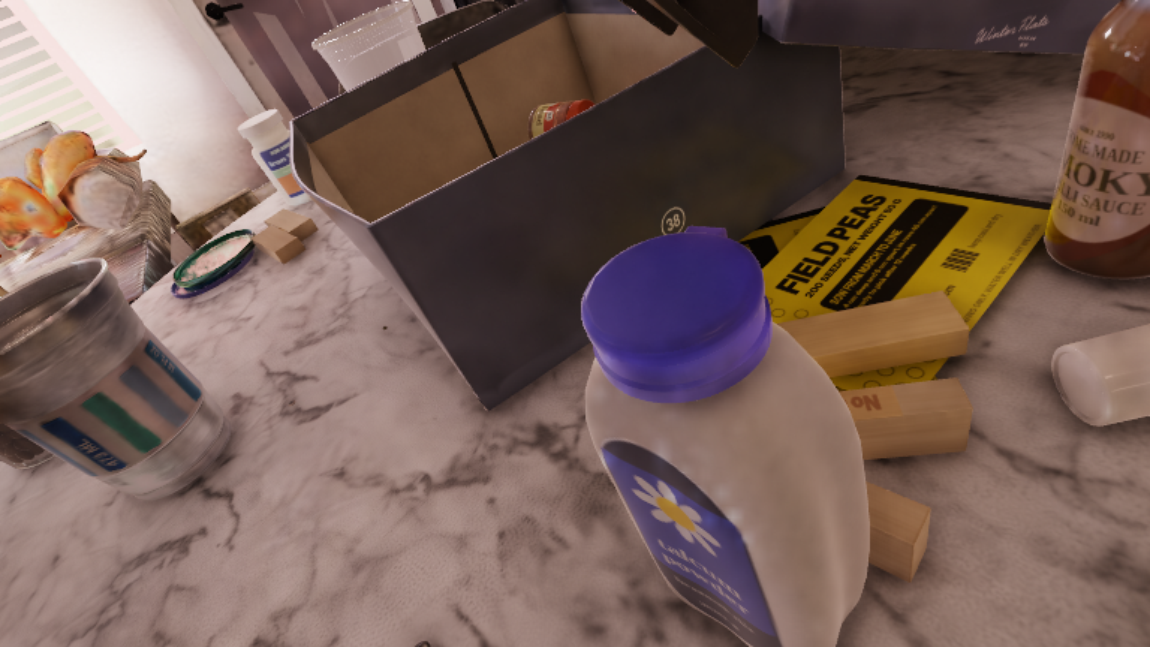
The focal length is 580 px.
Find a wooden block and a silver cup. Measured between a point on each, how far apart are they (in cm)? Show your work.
Wooden block: pixel (848, 349), depth ≈ 24.1 cm
Silver cup: pixel (166, 423), depth ≈ 32.8 cm
Difference in the image plane ≈ 34.7 cm
Depth difference = 32.8 − 24.1 = 8.7 cm
Straight-line distance = √(difference in the image plane² + depth difference²) = √(34.7² + 8.7²) = 35.8 cm
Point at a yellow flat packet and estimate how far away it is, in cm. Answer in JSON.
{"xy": [758, 240], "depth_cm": 34.5}
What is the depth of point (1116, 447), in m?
0.200
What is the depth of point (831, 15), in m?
0.267
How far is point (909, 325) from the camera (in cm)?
24.0
